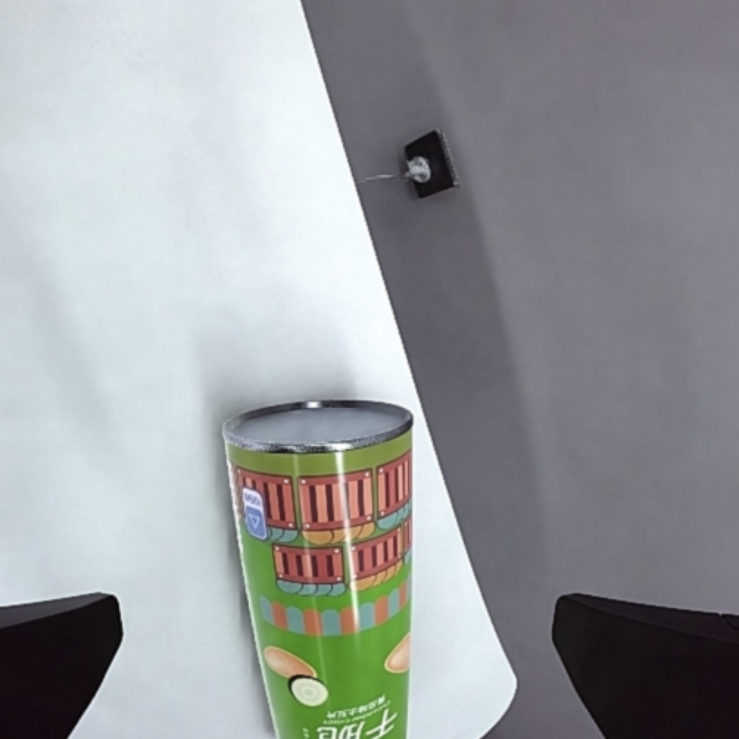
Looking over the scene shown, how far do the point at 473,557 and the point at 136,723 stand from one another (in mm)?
860

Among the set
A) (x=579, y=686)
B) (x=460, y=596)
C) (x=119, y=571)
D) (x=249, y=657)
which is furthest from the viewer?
(x=460, y=596)

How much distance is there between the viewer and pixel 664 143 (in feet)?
1.061

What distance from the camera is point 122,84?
13.8 centimetres

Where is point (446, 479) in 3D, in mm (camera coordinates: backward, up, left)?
(-889, -223, -159)

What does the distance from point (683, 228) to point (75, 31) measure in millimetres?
481

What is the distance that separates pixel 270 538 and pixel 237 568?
0.068 metres

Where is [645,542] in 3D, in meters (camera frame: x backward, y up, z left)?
(-0.502, -0.233, -0.381)

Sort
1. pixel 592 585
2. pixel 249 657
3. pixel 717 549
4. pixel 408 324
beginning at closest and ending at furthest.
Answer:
1. pixel 249 657
2. pixel 717 549
3. pixel 592 585
4. pixel 408 324

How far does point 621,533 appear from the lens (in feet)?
1.760

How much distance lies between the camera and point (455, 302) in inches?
26.65

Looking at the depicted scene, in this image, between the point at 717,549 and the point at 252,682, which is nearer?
the point at 252,682

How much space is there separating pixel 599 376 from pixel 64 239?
0.540 m

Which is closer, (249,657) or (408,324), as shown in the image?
(249,657)

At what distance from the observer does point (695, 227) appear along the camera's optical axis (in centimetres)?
33.4

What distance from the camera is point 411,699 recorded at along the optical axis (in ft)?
0.816

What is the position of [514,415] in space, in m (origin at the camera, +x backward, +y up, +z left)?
(-0.657, -0.070, -0.221)

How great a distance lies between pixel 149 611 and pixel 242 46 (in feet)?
0.848

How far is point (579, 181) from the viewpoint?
423 mm

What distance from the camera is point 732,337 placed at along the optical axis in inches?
13.29

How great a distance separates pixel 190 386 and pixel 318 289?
0.225 ft

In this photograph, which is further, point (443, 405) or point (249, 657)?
point (443, 405)

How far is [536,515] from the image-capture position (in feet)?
2.254
